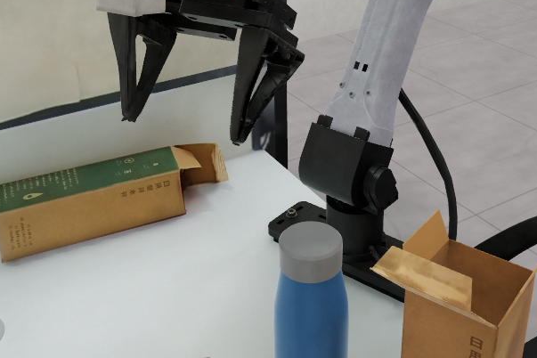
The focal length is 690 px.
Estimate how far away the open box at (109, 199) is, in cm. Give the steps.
Real size ≈ 8.6 cm
Endpoints: (100, 161), (118, 232)
Size in the image = sqrt((118 - 100)^2 + (232 - 161)^2) = 73 px
Depth = focal length * real size / size in the image = 690 * 8.6 / 73 = 81.3 cm
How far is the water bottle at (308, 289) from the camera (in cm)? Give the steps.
Real size ≈ 4.8 cm
Endpoints: (276, 289), (345, 289)
Size in the image = 345 - 276 = 69 px
Depth = focal length * real size / size in the image = 690 * 4.8 / 69 = 48.0 cm
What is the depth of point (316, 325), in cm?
47.3
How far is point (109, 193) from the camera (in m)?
0.783
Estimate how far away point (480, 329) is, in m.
0.394
